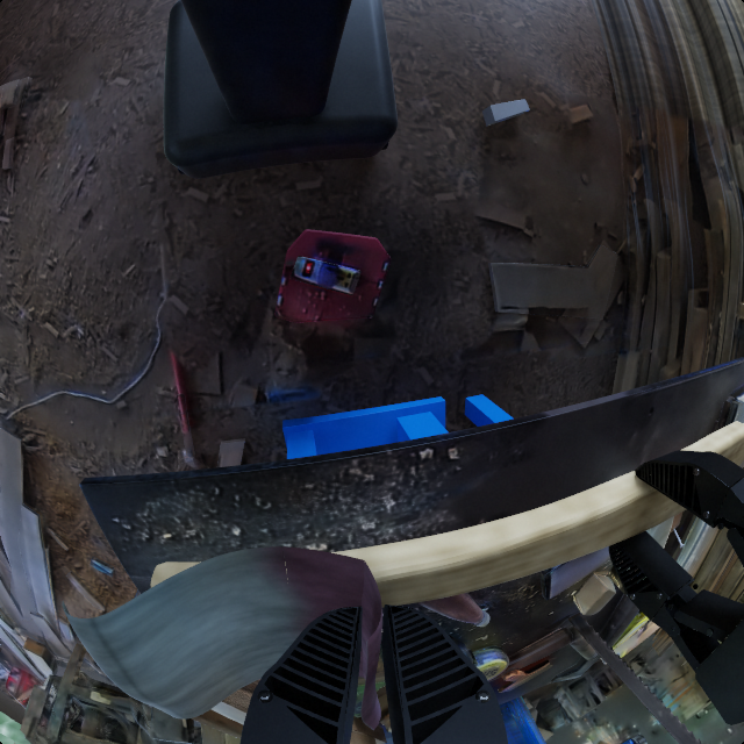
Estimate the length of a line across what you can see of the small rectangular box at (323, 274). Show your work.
Physical size ≈ 12.8 cm
Endpoints: (293, 267), (356, 283)
Size in the image = √((356 - 293)² + (283 - 267)²) = 65 px
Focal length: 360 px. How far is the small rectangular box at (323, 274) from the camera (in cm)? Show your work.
Distance from the camera = focal length · physical size / size in the image = 360 · 12.8 / 65 = 70.9 cm
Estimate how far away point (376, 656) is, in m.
0.084
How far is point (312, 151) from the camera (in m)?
0.642
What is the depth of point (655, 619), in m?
0.122
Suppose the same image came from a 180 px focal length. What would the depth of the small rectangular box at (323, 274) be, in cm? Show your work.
Distance from the camera = focal length · physical size / size in the image = 180 · 12.8 / 65 = 35.4 cm
